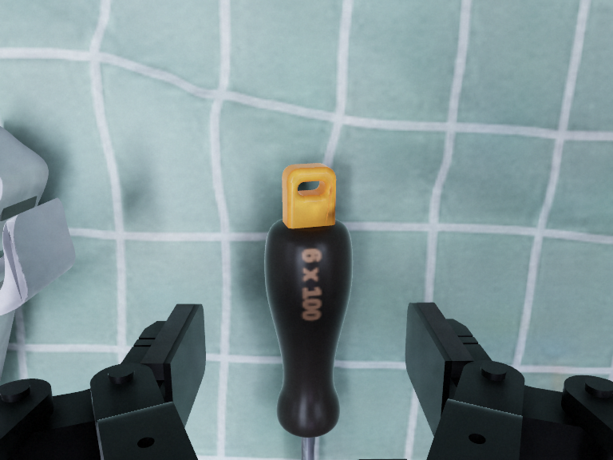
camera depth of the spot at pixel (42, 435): 9.6 cm.
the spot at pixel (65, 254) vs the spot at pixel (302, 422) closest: The spot at pixel (65, 254).
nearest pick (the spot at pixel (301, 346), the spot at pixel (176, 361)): The spot at pixel (176, 361).
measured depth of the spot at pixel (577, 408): 9.7 cm.
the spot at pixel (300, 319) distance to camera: 16.8 cm.
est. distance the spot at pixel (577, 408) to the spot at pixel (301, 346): 9.4 cm.
